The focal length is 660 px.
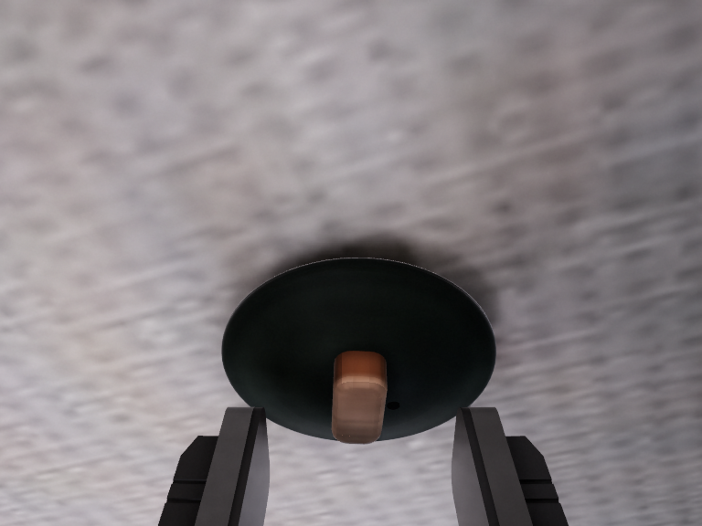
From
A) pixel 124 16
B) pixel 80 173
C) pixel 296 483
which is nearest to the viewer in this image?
pixel 124 16

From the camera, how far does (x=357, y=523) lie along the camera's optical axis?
22.7 centimetres

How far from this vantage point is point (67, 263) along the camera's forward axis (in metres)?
0.15

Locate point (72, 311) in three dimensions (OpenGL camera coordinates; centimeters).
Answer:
(-6.6, -1.2, -15.7)

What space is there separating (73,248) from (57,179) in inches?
0.72

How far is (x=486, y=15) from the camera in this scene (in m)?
0.11

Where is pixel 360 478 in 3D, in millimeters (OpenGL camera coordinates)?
(3, -68, -207)

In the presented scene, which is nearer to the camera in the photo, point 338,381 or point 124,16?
point 124,16

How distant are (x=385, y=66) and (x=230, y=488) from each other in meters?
0.07

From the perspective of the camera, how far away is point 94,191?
134 mm

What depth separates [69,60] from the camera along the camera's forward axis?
0.377ft

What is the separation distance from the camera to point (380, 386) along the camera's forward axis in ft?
0.43

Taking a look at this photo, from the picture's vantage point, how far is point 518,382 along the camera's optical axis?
0.17 meters

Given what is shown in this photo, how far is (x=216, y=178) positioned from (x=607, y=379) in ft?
0.37

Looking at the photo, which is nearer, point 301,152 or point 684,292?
point 301,152

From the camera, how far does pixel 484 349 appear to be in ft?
0.47

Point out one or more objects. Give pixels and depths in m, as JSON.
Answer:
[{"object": "dark round disc", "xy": [365, 366], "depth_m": 0.134}]

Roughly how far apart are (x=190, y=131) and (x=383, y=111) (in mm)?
36
